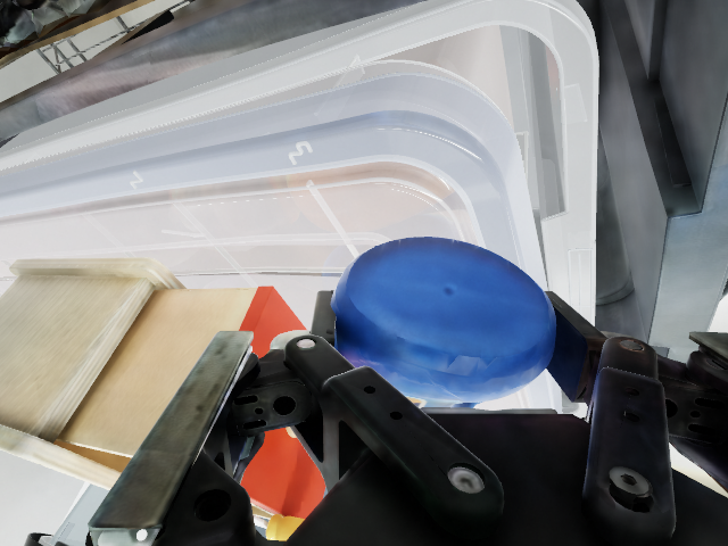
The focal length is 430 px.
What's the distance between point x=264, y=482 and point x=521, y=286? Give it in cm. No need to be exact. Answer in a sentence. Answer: In the real scene, point x=264, y=482 and point x=521, y=286 are separated by 15 cm, point to point.
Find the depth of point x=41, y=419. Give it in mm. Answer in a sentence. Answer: Looking through the camera, point x=41, y=419 is about 192 mm away.
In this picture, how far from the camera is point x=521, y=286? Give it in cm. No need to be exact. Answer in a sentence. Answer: Point x=521, y=286 appears at a camera distance of 14 cm.
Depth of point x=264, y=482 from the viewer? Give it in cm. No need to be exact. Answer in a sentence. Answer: The distance from the camera to point x=264, y=482 is 20 cm.
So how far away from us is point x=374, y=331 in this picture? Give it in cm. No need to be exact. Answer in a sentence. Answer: The camera sees point x=374, y=331 at a depth of 13 cm.
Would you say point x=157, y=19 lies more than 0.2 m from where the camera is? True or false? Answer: True
